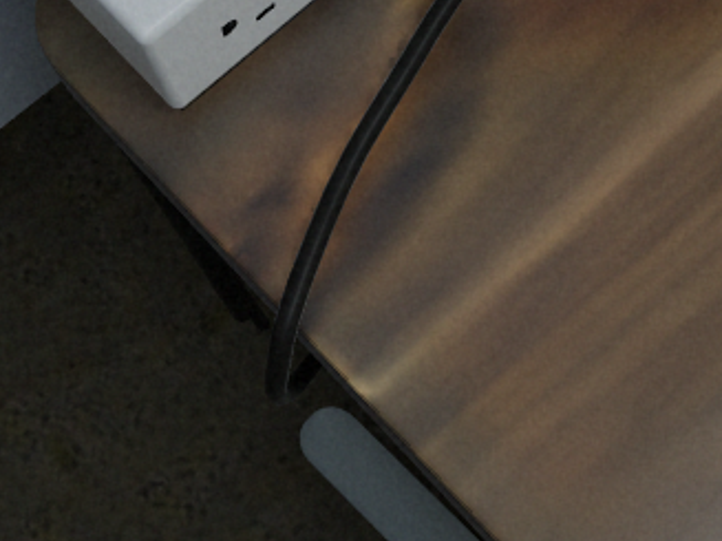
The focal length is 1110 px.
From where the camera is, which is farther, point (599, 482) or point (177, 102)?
point (177, 102)

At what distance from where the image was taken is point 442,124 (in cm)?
32.5

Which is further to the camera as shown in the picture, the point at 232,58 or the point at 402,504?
the point at 402,504

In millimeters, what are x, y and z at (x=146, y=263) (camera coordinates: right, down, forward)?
(-236, -7, 1224)

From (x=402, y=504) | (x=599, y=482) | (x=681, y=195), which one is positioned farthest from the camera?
(x=402, y=504)

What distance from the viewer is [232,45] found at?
317 mm

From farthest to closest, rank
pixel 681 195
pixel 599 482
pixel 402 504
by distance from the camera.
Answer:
pixel 402 504
pixel 681 195
pixel 599 482

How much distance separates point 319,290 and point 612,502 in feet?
0.324

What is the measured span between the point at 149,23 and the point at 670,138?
5.95 inches

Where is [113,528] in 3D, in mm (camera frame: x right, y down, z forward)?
(-256, 267, 1149)

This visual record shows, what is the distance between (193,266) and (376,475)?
30.8cm

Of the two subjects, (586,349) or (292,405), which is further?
(292,405)

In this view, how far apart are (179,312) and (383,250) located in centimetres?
91.6

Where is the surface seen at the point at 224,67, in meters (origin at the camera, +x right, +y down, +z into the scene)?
(-0.040, -0.059, 0.323)

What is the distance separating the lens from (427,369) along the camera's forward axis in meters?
0.306

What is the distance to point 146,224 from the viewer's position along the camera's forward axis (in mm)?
1236

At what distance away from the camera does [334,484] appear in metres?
1.126

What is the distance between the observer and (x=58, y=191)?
49.23 inches

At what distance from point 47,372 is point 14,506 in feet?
0.471

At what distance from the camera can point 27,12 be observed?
0.387m

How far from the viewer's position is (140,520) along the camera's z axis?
115.0 centimetres

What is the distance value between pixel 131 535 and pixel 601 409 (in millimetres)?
928

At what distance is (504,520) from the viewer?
29.4cm
